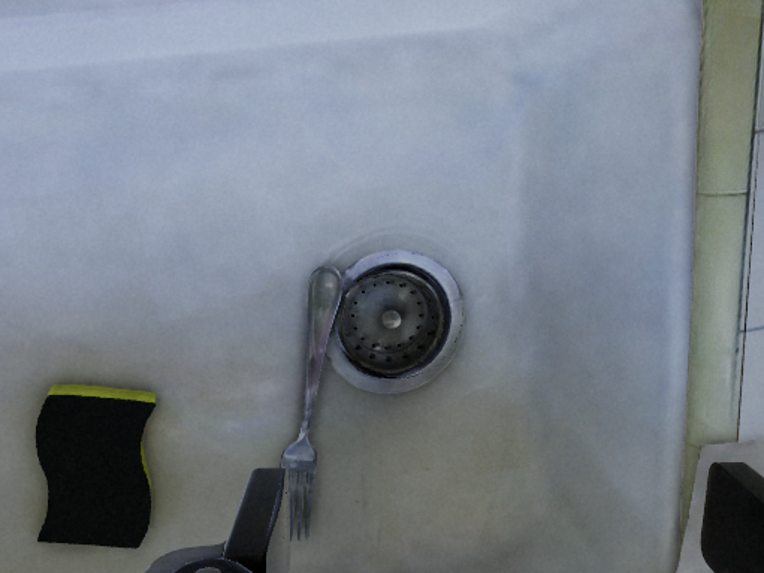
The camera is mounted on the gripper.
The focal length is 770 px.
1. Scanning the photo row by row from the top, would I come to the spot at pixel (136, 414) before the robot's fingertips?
Yes.
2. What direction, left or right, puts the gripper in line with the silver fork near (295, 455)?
My answer: left.
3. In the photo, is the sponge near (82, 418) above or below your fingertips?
In the photo, the sponge near (82, 418) is above the fingertips.
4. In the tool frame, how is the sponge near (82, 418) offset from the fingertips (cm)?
The hand-frame displacement from the fingertips to the sponge near (82, 418) is 21.6 centimetres to the left, 10.6 centimetres down and 34.6 centimetres forward.
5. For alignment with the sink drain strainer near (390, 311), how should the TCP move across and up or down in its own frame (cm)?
Aligning the claw with the sink drain strainer near (390, 311) in the gripper's frame takes 0.3 centimetres to the left and 4.9 centimetres down.
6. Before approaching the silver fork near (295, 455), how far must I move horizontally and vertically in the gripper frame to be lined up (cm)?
To center the silver fork near (295, 455) on the tool axis, the gripper moves 7.8 centimetres to the left and 15.8 centimetres down.
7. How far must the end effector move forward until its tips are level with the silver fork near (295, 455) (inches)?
About 15.7 inches along the axis.
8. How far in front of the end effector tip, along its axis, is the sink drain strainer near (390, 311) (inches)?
Looks like 16.3 inches.
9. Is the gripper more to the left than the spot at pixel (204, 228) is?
No
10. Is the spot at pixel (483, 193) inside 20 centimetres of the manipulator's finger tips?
No
